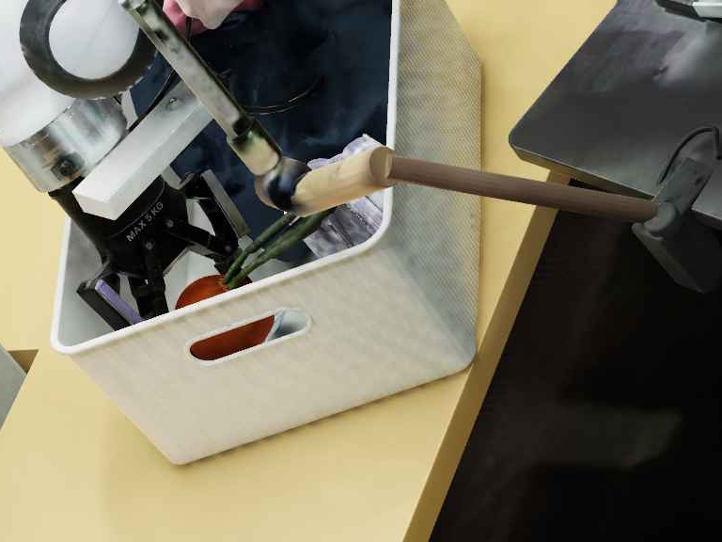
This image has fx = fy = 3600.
Based on this photo, what's the distance between the plush vegetable toy at <196, 294> and the surface at <144, 380>?
Answer: 0.3 ft.
What's the range from the camera to the surface at <463, 444>?
(a) 8.9 ft
(b) 4.1 ft
Answer: a
How much distance lies between the surface at <463, 444> and the surface at <277, 39>, point to point?
(a) 1.2 ft
(b) 0.3 ft
(c) 0.6 ft
Answer: a
The plush vegetable toy at <196, 294> — depth?
(a) 5.5 ft
(b) 9.1 ft
(c) 14.9 ft
(d) 3.3 ft
Answer: b
Checking: how far is the surface at <141, 286> from the surface at <576, 130>?
(a) 1.2 ft
(b) 2.4 ft
Answer: a
